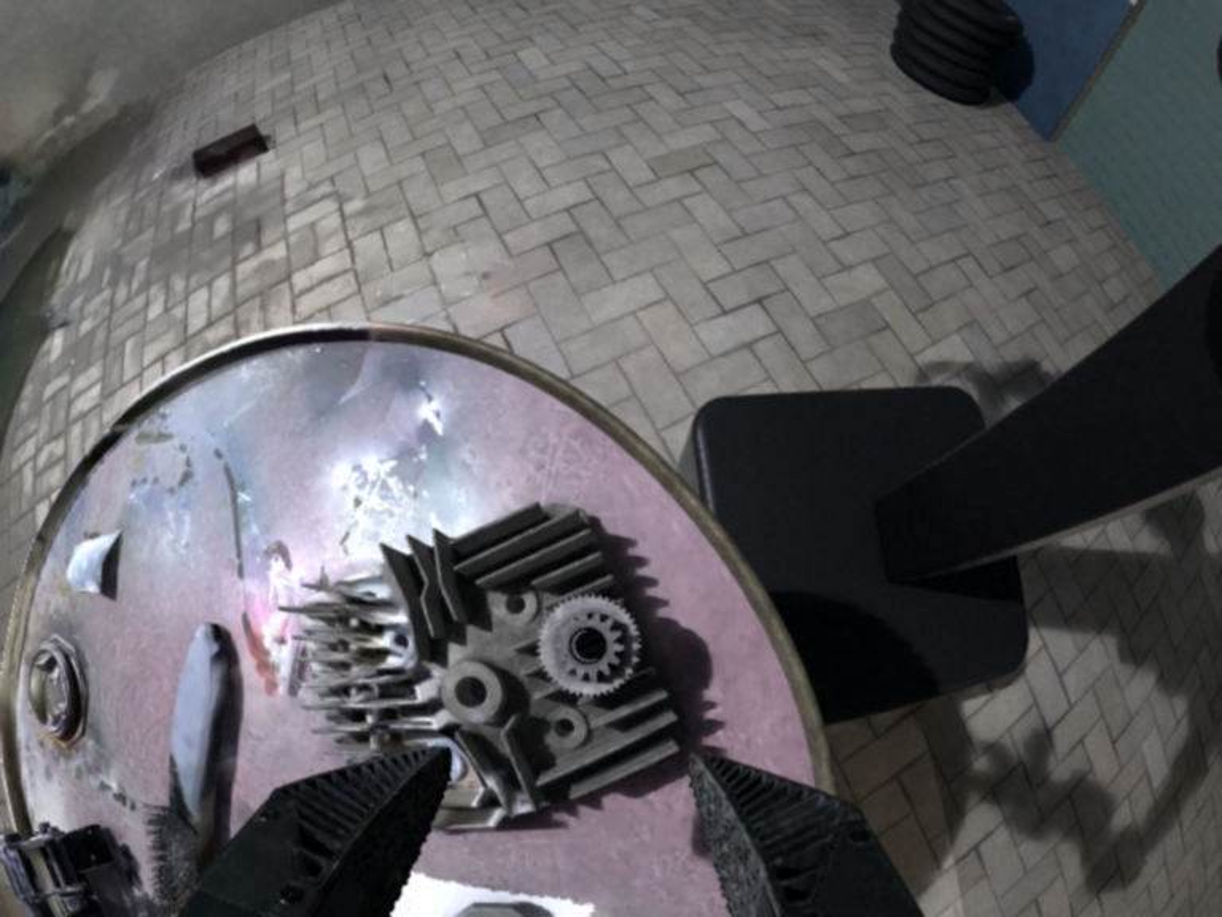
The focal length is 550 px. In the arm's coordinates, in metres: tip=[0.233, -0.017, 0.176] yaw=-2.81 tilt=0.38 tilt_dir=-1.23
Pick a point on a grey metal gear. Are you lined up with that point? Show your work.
Grey metal gear: pixel (611, 675)
Going straight down, the gripper lands at: (585, 714)
Error right in the picture ≈ 0.012 m
Error up in the picture ≈ 0.020 m
Picture right, in the arm's axes = (cos(yaw), sin(yaw)) = (cos(-2.81), sin(-2.81)) = (-0.946, -0.326)
Picture up, in the arm's axes = (-sin(yaw), cos(yaw)) = (0.326, -0.946)
Move = error right * picture right + error up * picture up = 0.012 * (-0.946, -0.326) + 0.020 * (0.326, -0.946) = (-0.005, -0.023) m
New position = tip + move = (0.233, -0.017) + (-0.005, -0.023) = (0.228, -0.040) m
Distance to move = sqrt((-0.005)^2 + (-0.023)^2) = 0.024 m
Lined up (within 0.02 m)? 0.024 >= 0.02, so no
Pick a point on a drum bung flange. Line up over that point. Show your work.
Drum bung flange: pixel (77, 720)
Going straight down, the gripper lands at: (585, 714)
Error right in the picture ≈ -0.346 m
Error up in the picture ≈ -0.064 m
Picture right, in the arm's axes = (cos(yaw), sin(yaw)) = (cos(-2.81), sin(-2.81)) = (-0.946, -0.326)
Picture up, in the arm's axes = (-sin(yaw), cos(yaw)) = (0.326, -0.946)
Move = error right * picture right + error up * picture up = -0.346 * (-0.946, -0.326) + (-0.064) * (0.326, -0.946) = (0.306, 0.173) m
New position = tip + move = (0.233, -0.017) + (0.306, 0.173) = (0.539, 0.156) m
Distance to move = sqrt(0.306^2 + 0.173^2) = 0.352 m
Lined up already (within 0.02 m)? 0.352 >= 0.02, so no
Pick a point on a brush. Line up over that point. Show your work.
Brush: pixel (198, 737)
Going straight down, the gripper lands at: (585, 714)
Error right in the picture ≈ -0.208 m
Error up in the picture ≈ -0.040 m
Picture right, in the arm's axes = (cos(yaw), sin(yaw)) = (cos(-2.81), sin(-2.81)) = (-0.946, -0.326)
Picture up, in the arm's axes = (-sin(yaw), cos(yaw)) = (0.326, -0.946)
Move = error right * picture right + error up * picture up = -0.208 * (-0.946, -0.326) + (-0.040) * (0.326, -0.946) = (0.184, 0.106) m
New position = tip + move = (0.233, -0.017) + (0.184, 0.106) = (0.417, 0.089) m
Distance to move = sqrt(0.184^2 + 0.106^2) = 0.212 m
Lined up already (within 0.02 m)? 0.212 >= 0.02, so no
